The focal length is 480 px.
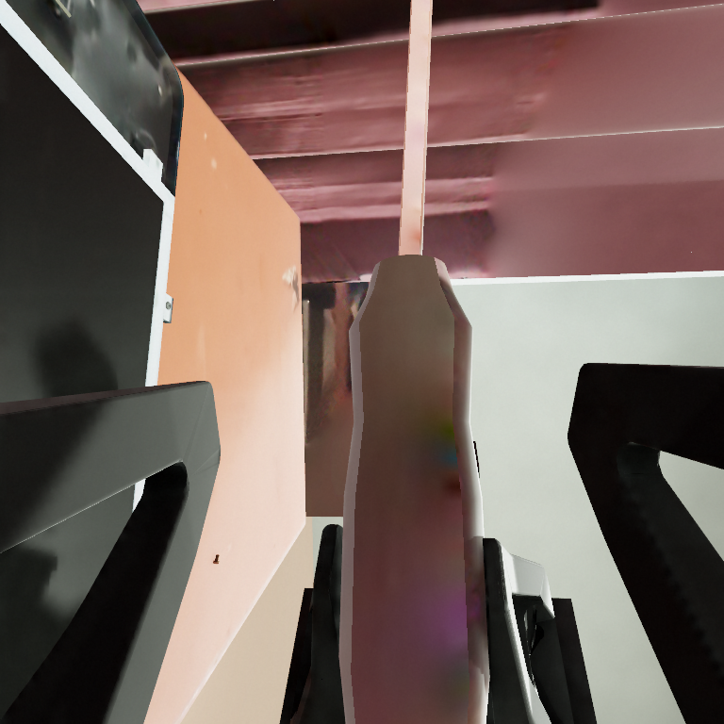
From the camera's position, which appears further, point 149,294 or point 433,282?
point 149,294

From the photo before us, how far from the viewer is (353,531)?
10.0 centimetres

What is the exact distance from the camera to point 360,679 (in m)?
0.092

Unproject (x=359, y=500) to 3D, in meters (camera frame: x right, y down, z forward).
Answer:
(0.000, 0.029, 0.100)

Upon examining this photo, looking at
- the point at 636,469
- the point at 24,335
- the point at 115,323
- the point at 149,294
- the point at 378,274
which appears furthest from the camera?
the point at 149,294

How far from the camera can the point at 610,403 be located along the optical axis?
6.6 cm

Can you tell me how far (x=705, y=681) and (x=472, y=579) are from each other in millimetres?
49

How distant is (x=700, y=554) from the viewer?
0.056 meters

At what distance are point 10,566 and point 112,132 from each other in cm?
17.3

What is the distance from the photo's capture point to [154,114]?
0.857 feet

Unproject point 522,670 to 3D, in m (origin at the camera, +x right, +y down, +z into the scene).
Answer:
(0.032, 0.062, 0.097)

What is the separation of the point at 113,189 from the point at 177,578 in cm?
19.7

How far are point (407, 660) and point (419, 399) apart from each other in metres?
0.049

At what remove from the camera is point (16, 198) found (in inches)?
6.13

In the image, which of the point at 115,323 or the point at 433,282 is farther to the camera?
the point at 115,323

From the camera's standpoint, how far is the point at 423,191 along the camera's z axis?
0.403 ft

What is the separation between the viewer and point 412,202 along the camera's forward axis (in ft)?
0.395
